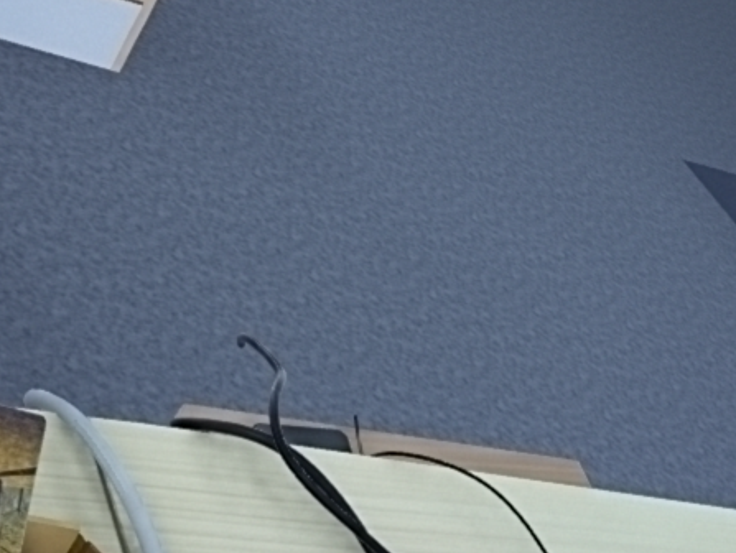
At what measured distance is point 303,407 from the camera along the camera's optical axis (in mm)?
2067

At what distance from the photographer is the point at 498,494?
0.74 metres

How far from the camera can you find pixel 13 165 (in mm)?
2139

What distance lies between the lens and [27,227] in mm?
2037

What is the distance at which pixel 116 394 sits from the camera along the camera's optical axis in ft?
6.11

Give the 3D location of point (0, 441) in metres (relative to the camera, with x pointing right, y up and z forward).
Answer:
(-0.127, -0.057, 0.486)

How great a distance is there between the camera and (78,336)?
75.28 inches

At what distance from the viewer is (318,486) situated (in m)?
0.68

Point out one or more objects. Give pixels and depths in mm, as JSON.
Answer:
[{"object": "grey cable", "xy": [97, 440], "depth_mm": 614}]

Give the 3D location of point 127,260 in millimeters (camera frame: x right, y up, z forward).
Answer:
(-358, 23, 2109)

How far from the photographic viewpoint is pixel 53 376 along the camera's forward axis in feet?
5.98
